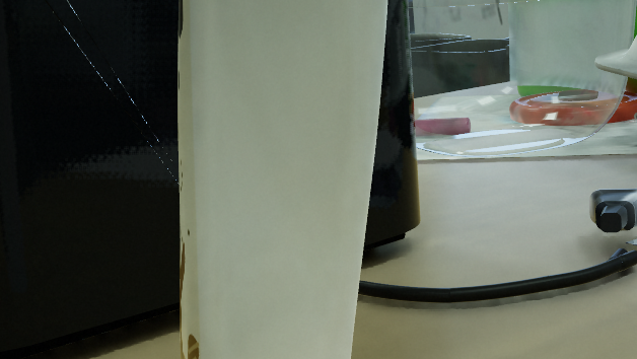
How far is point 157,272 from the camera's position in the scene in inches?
18.70

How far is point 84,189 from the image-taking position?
0.451 metres

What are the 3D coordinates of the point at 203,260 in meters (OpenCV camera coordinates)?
(-0.027, 0.019, 0.310)

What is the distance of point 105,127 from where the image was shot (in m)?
0.454

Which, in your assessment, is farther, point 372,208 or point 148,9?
point 372,208

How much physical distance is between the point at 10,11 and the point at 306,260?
0.531 ft

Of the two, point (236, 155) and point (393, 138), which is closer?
point (236, 155)

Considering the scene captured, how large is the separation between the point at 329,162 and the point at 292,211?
0.015 m

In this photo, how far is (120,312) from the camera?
1.527ft

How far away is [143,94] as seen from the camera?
1.520 ft

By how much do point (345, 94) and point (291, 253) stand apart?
4.1 centimetres

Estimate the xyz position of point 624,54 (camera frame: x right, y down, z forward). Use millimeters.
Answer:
(179, -73, 751)

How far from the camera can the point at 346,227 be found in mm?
320

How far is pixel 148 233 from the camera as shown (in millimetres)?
471

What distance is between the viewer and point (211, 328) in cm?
31.4

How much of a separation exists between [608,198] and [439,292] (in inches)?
4.17

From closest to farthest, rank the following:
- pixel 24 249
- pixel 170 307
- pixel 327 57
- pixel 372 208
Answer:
pixel 327 57 → pixel 24 249 → pixel 170 307 → pixel 372 208
